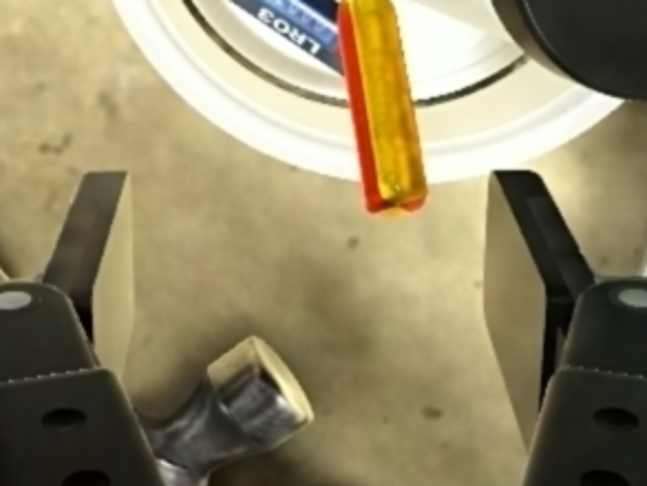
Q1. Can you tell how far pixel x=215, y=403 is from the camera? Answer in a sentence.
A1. The depth is 30.8 cm.

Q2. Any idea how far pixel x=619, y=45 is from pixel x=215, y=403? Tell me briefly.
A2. Roughly 14.0 cm.

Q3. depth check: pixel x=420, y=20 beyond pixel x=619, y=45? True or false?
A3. True

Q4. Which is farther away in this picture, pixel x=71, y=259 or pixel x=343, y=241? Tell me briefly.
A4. Probably pixel x=343, y=241.

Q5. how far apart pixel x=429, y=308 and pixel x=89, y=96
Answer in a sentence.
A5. It comes to 9.5 cm.

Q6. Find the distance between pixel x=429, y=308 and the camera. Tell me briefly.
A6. 32.9 cm or so.

